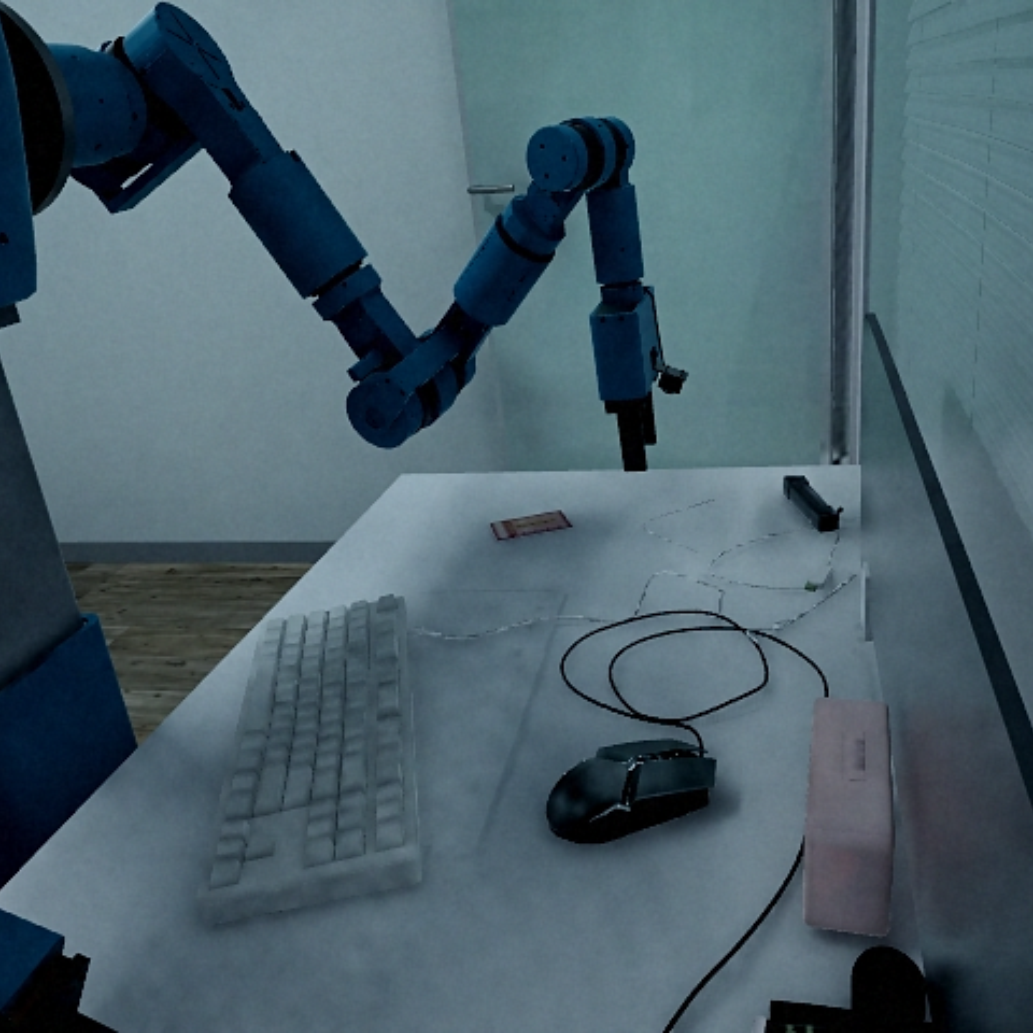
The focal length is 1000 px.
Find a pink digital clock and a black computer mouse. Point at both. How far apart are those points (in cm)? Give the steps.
Pink digital clock: pixel (844, 840), depth ≈ 53.1 cm
Black computer mouse: pixel (590, 812), depth ≈ 64.2 cm
Offset across the image ≈ 13.3 cm
Depth offset = 64.2 - 53.1 = 11.1 cm
Straight-line distance = sqrt(offset across the image^2 + depth offset^2) = sqrt(13.3^2 + 11.1^2) = 17.3 cm
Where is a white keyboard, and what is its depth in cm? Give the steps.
Location: (347, 726)
Opposite edges: (228, 763), (415, 753)
Apparent span = sqrt((415 - 228)^2 + (763 - 753)^2) = 187 px
Physical span ≈ 14.1 cm
Distance from the camera = focal length * physical span / apparent span = 1000 * 14.1 / 187 = 75.4 cm
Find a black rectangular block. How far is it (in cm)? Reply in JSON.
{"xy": [797, 489], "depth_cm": 111.7}
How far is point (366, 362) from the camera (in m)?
1.02
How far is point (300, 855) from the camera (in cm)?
62.7
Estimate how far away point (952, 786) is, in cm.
41.7
